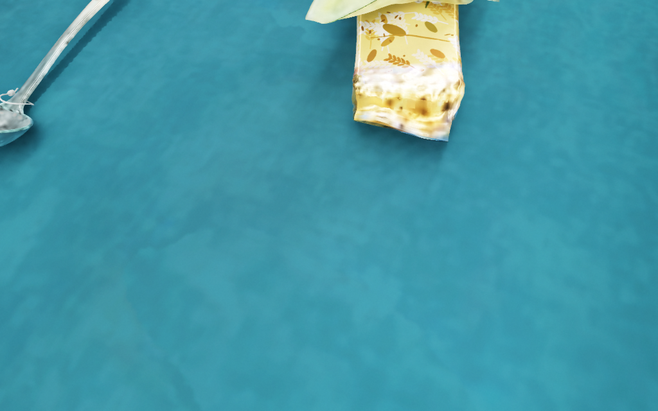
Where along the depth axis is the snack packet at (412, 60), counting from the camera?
around 0.242 meters

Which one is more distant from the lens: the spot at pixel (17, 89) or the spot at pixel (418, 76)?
the spot at pixel (17, 89)

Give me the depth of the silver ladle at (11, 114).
around 0.303 meters

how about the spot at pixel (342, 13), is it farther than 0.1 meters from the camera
yes

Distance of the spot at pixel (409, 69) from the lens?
around 0.239 meters

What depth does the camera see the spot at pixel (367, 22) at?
around 0.261 meters

